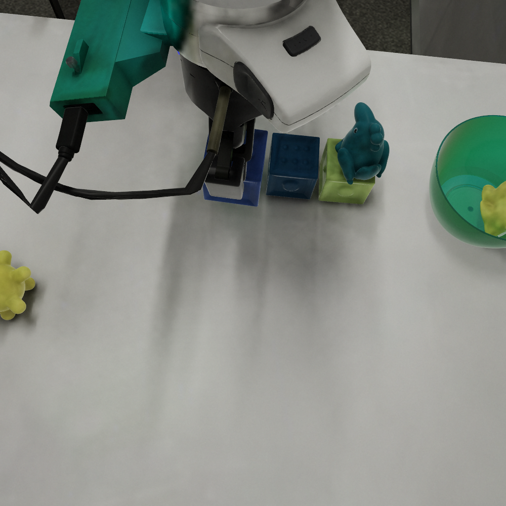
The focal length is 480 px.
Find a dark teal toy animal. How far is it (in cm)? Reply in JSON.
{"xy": [358, 163], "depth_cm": 50.1}
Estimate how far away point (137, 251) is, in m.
0.544
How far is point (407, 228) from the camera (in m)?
0.567
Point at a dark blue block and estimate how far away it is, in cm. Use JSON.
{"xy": [293, 171], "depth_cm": 52.7}
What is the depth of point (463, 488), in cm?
47.2
